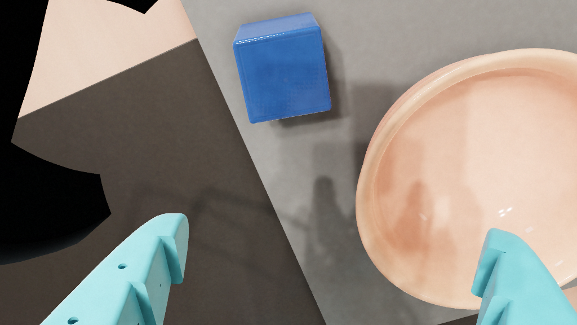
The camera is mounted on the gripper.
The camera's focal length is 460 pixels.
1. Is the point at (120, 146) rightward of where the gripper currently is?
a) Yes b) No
b
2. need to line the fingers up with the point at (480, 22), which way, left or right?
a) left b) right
b
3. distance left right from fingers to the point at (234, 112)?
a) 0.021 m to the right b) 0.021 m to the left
b
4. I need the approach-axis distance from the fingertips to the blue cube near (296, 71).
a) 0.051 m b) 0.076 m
b
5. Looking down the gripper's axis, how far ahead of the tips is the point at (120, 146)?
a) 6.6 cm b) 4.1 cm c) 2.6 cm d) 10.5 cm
d
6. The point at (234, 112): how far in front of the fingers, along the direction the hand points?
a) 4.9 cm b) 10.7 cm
b
